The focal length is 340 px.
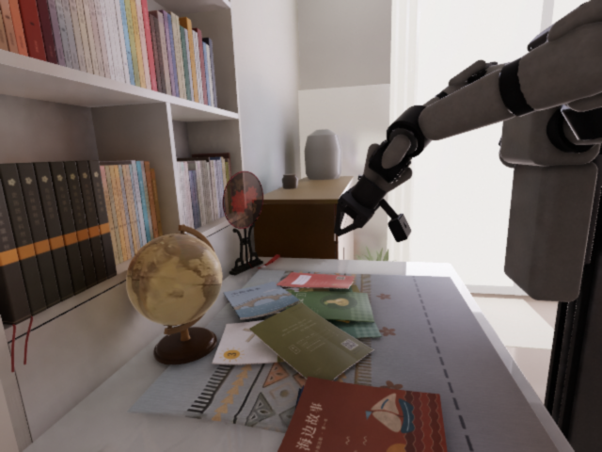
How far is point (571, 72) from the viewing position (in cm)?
32.9

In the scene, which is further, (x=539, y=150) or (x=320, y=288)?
(x=320, y=288)

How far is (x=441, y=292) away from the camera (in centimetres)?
101.2

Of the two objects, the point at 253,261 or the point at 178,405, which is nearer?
the point at 178,405

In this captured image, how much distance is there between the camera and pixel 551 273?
67.7 cm

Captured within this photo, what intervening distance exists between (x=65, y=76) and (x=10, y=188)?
0.729 feet

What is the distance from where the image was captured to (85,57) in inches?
25.03

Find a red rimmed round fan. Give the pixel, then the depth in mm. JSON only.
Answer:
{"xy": [243, 201], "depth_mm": 1225}

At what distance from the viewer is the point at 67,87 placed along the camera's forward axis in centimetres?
64.8

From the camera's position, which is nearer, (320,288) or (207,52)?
(320,288)

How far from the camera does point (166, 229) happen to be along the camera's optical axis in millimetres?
945

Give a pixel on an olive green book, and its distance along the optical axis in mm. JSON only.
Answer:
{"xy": [285, 330], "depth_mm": 762}

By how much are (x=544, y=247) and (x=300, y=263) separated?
827 millimetres

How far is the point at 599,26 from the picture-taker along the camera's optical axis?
0.317 m

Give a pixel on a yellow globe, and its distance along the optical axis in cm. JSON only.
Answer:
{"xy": [162, 268], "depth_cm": 64.9}

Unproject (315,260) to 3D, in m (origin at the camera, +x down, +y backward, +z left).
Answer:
(0.139, -1.359, -0.059)

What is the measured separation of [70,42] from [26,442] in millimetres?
667

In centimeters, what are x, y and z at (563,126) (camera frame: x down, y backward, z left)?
(-17.5, -59.4, -46.4)

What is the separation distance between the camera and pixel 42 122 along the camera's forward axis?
2.555 ft

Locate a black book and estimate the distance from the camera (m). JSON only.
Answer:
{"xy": [32, 198], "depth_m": 0.523}

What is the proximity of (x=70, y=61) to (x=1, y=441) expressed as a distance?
0.629 metres
